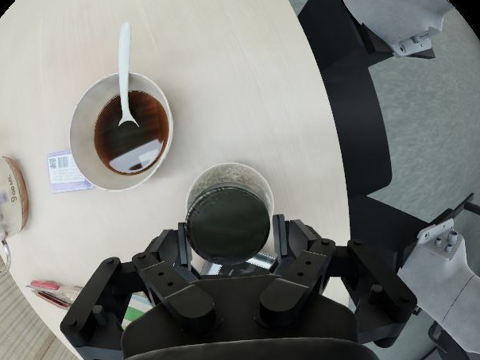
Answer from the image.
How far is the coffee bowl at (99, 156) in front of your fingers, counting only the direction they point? 6.8 centimetres.
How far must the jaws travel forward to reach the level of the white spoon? 4.2 centimetres.
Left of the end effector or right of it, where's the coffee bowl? Left.
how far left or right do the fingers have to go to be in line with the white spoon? 10.3 centimetres left.
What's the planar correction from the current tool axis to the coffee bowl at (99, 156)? 15.3 centimetres left, 6.2 centimetres up.
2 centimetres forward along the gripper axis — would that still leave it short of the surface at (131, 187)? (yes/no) Yes.
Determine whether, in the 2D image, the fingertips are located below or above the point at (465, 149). Below.
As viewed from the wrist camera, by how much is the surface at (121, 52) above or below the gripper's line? 15.9 centimetres up.
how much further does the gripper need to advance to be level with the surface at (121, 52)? 2.1 centimetres.
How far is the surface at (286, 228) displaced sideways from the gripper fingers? 5.1 centimetres right.
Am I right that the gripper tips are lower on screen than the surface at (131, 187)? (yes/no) Yes.
